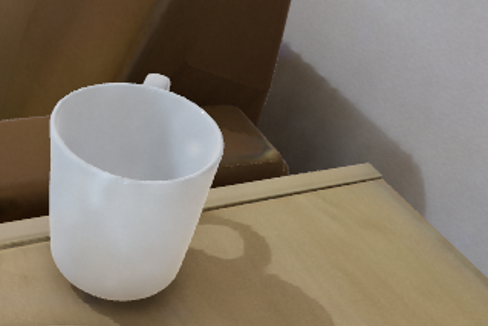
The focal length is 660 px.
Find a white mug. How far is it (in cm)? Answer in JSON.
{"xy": [112, 199], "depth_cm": 31.6}
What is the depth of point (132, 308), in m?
0.382
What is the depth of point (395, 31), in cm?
73.0
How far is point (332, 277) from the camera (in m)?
0.434
